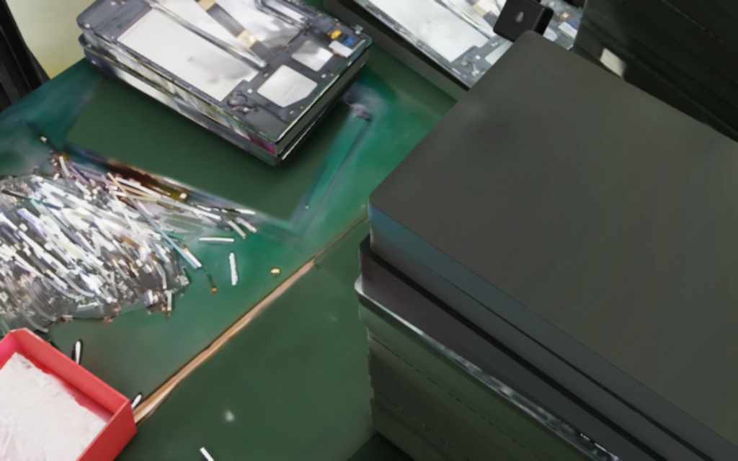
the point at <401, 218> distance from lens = 49.1 centimetres.
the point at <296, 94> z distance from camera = 87.1 centimetres.
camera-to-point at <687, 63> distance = 73.4 centimetres.
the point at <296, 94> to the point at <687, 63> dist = 34.0 centimetres.
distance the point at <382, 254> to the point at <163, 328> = 35.6 centimetres.
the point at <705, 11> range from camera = 68.7 centimetres.
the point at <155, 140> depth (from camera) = 93.2 centimetres.
